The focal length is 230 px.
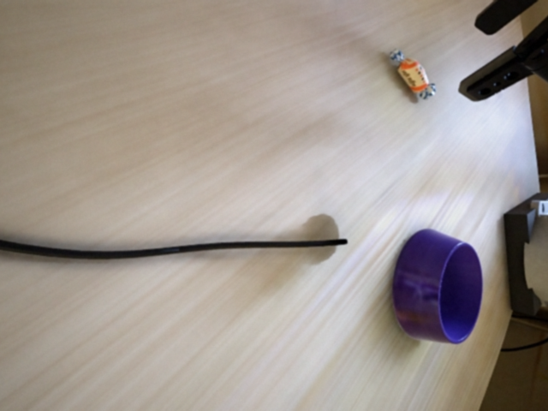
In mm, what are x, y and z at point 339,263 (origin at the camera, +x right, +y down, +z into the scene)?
(55, 49, 193)

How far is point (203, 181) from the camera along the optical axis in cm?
13.6

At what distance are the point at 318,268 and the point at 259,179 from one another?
0.283 feet

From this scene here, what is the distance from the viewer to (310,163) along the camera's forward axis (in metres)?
0.18

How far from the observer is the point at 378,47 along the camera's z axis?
0.22 meters

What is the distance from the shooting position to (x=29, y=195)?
9.7 centimetres

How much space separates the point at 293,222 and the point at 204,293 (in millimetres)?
76

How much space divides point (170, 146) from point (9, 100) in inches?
2.50

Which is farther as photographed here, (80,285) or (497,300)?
(497,300)

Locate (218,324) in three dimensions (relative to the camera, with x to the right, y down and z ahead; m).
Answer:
(-0.035, 0.074, 0.140)

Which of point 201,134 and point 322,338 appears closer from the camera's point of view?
point 201,134

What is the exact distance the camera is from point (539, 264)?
35.6cm

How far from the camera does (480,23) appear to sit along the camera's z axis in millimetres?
204

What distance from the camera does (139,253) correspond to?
115 millimetres

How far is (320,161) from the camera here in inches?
7.20

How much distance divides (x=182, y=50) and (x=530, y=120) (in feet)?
2.21

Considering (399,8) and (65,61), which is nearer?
(65,61)
